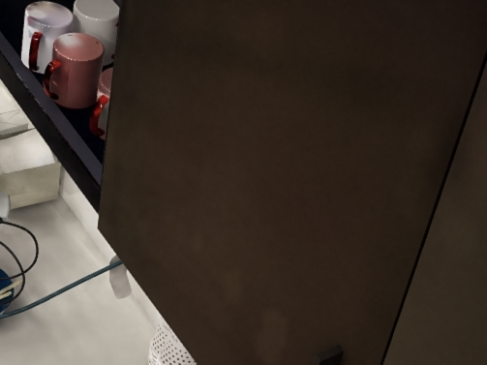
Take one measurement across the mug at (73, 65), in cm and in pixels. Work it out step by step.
Real span ≈ 12.1 cm
Edge pixels: (66, 107), (79, 33)
Apparent span = √((79 - 66)² + (107 - 33)²) = 75 px
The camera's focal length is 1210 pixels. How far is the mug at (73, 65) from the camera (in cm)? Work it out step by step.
Distance from the camera = focal length × real span / apparent span = 1210 × 12.1 / 75 = 195.2 cm
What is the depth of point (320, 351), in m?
1.351
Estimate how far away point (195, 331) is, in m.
1.613
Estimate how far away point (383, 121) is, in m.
1.152
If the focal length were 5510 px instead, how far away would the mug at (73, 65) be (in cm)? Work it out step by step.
Distance from the camera = focal length × real span / apparent span = 5510 × 12.1 / 75 = 888.9 cm
